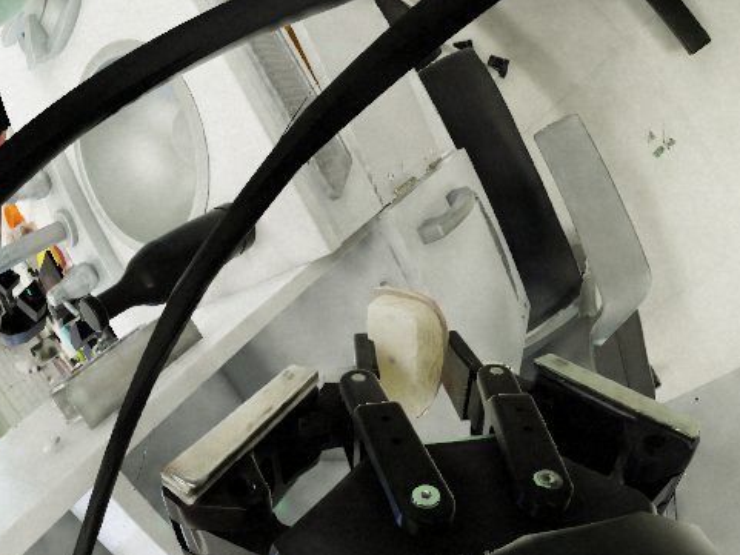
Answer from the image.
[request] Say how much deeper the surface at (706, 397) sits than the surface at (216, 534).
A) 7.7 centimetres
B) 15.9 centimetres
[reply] B
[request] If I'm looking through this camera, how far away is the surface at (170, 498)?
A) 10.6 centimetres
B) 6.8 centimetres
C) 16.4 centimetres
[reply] B
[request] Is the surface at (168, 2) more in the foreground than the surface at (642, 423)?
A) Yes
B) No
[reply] B
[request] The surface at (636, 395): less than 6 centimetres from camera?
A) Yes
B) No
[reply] B
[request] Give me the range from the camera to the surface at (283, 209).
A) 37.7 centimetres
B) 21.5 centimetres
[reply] B
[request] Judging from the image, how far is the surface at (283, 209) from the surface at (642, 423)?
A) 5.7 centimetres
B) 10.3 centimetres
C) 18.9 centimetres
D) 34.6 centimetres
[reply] C
